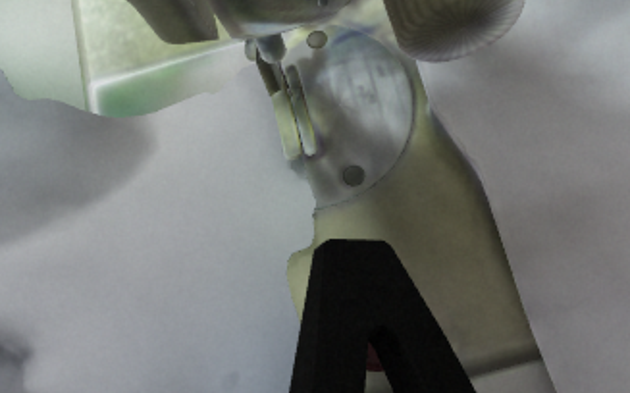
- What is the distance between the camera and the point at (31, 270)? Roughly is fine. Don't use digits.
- Twenty-six centimetres.
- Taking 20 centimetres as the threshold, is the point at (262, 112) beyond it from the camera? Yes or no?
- Yes.
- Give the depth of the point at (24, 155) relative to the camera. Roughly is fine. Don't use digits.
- Twenty-eight centimetres.
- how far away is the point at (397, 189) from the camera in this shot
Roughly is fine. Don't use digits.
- Twenty-seven centimetres.
